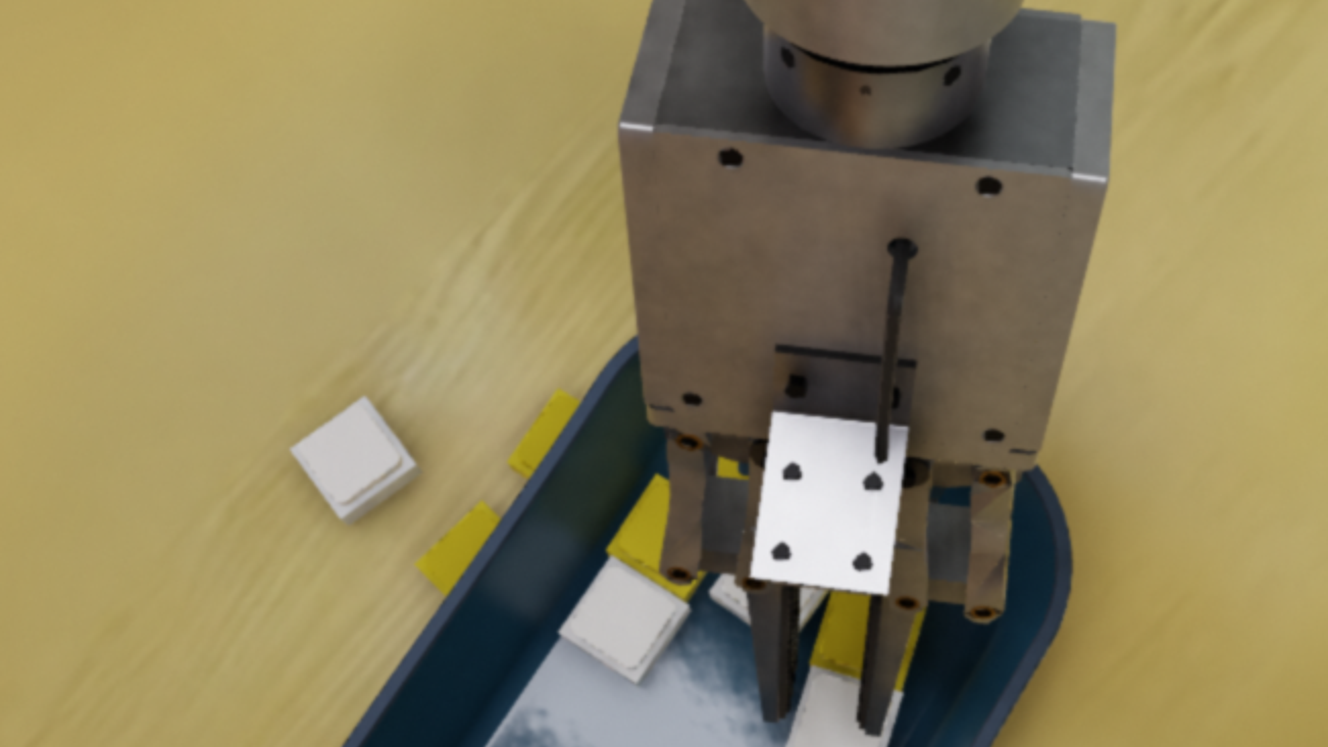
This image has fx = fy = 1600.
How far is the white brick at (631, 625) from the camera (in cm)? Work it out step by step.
Physical size ≈ 3.1 cm
Edges: (584, 594), (664, 647)
Size in pixels = √((664 − 584)² + (647 − 594)²) = 96 px
Depth = focal length × physical size ÷ size in pixels = 1600 × 3.1 ÷ 96 = 51.7 cm
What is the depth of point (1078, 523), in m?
0.541
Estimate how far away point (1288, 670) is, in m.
0.529
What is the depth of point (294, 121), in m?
0.580
